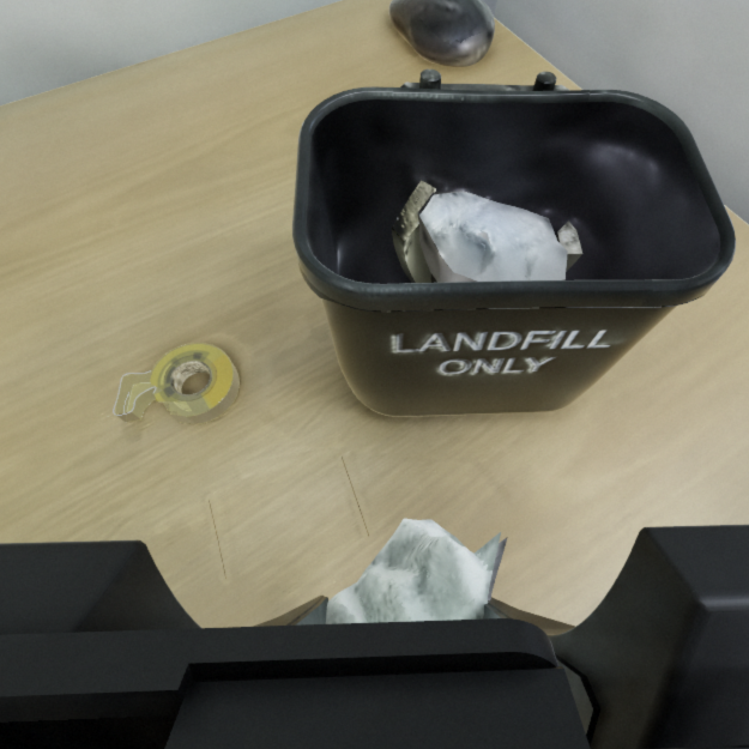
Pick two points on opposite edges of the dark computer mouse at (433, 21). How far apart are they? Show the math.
True size ≈ 12.0 cm
Edges: (388, 10), (493, 37)
Apparent size = √((493 − 388)² + (37 − 10)²) = 108 px
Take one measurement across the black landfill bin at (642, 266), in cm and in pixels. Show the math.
True size ≈ 19.0 cm
Edges: (295, 247), (734, 233)
Apparent size = √((734 − 295)² + (247 − 233)²) = 439 px
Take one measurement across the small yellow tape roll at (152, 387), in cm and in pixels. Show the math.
True size ≈ 7.7 cm
Edges: (120, 382), (239, 384)
Apparent size = √((239 − 120)² + (384 − 382)²) = 119 px
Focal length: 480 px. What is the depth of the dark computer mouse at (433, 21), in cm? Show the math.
Distance from the camera = focal length × true size ÷ apparent size = 480 × 12.0 ÷ 108 = 53.3 cm
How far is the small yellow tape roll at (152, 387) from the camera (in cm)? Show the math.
Distance from the camera = focal length × true size ÷ apparent size = 480 × 7.7 ÷ 119 = 31.1 cm
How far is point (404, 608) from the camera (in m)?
0.13
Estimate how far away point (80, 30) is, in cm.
52.4
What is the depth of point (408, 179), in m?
0.28
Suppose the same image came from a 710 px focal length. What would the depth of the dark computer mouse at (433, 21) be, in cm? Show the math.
Distance from the camera = focal length × true size ÷ apparent size = 710 × 12.0 ÷ 108 = 78.9 cm
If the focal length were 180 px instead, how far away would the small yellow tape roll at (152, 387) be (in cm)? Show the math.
Distance from the camera = focal length × true size ÷ apparent size = 180 × 7.7 ÷ 119 = 11.6 cm
